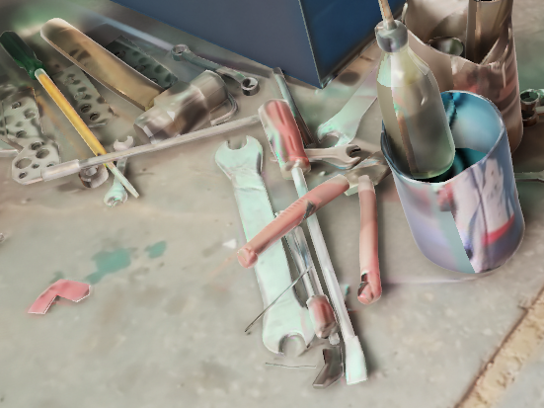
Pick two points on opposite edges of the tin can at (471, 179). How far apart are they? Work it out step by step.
True size ≈ 9.3 cm
Endpoints: (401, 204), (512, 165)
Size in the image = √((512 - 401)² + (204 - 165)²) = 118 px
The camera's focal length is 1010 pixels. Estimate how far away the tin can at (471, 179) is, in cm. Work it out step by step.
Distance from the camera = focal length × true size / size in the image = 1010 × 9.3 / 118 = 79.6 cm
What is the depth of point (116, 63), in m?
1.064
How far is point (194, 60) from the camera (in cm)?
108.4
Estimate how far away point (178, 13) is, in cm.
112.1
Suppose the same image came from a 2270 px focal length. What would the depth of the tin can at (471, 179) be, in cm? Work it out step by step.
Distance from the camera = focal length × true size / size in the image = 2270 × 9.3 / 118 = 178.9 cm
